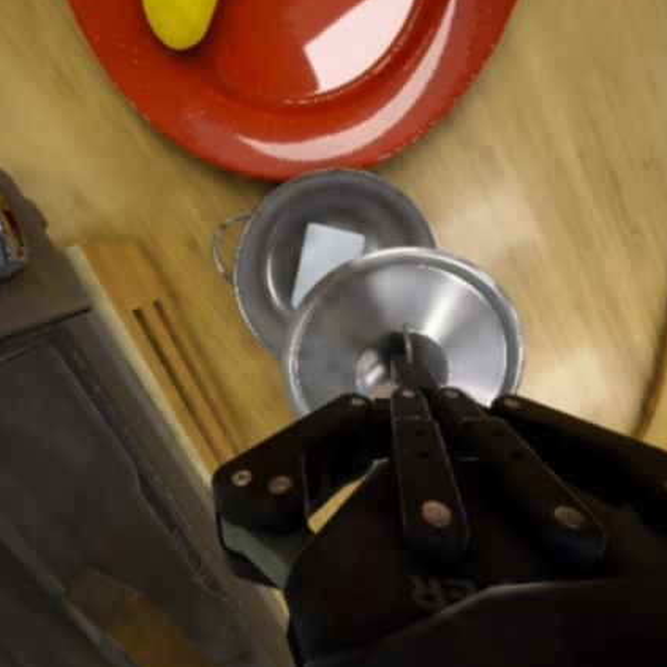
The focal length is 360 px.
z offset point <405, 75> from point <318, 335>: 3.7 centimetres.
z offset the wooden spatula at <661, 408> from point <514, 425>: 16.7 centimetres.
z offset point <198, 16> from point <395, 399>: 7.1 centimetres.
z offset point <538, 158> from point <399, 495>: 15.7 centimetres.
